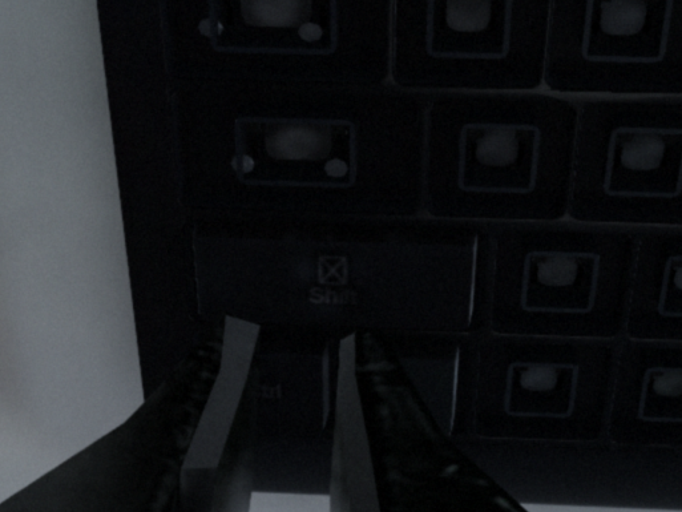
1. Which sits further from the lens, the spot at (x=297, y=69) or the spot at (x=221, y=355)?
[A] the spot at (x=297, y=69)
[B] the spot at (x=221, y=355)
[A] the spot at (x=297, y=69)
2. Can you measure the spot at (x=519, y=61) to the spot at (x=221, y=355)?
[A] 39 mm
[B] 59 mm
[B] 59 mm
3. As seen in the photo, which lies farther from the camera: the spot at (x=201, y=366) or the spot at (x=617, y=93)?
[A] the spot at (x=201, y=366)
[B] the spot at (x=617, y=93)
[B] the spot at (x=617, y=93)
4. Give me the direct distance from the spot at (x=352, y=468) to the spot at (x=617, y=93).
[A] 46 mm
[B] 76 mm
[B] 76 mm
